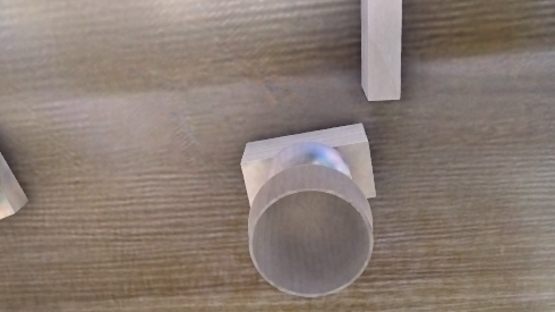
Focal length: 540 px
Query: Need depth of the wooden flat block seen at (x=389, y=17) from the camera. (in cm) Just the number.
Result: 23.1
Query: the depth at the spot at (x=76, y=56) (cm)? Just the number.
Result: 27.3
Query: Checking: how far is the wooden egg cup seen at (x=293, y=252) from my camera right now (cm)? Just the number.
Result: 22.7
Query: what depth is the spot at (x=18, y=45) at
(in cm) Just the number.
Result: 27.2
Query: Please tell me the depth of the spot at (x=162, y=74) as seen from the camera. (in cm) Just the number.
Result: 27.4
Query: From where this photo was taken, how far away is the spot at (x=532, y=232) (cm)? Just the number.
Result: 29.8
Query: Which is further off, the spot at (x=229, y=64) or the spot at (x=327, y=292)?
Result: spot at (x=229, y=64)
